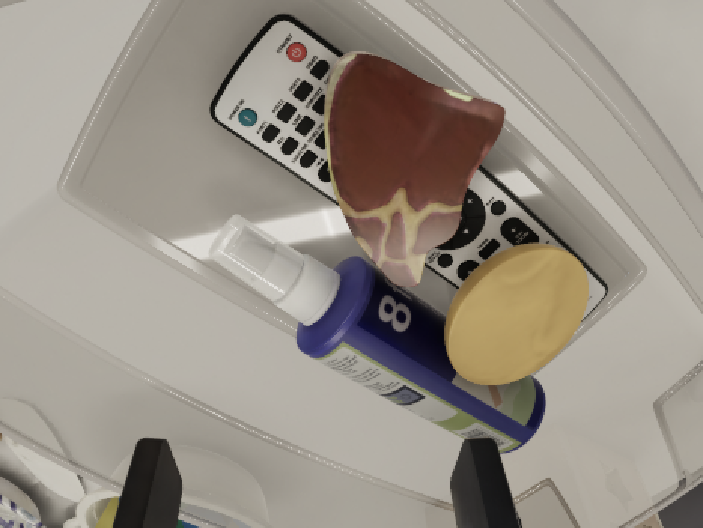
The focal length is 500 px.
From where the camera sits, does the toy steak located at (407, 136) lie nearer than the toy food located at (527, 310)?

Yes

Guess how far point (533, 247) is from the lens. [cm] Number only.

19.3

hey which is further back, the clear cap located at (235, 248) or point (342, 131)

clear cap located at (235, 248)

Estimate the distance from the camera to point (491, 507). [cm] Number only.

8.7

please estimate depth for point (535, 267)
[cm] Number only.

19.6

What is the distance between the camera and point (512, 414) in cm? Number only.

24.2

How far do you reckon point (535, 267) is from the toy food located at (527, 310) in cm? Number only.

2.2

Is point (380, 208) in excess of 38 centimetres from the lens?

No

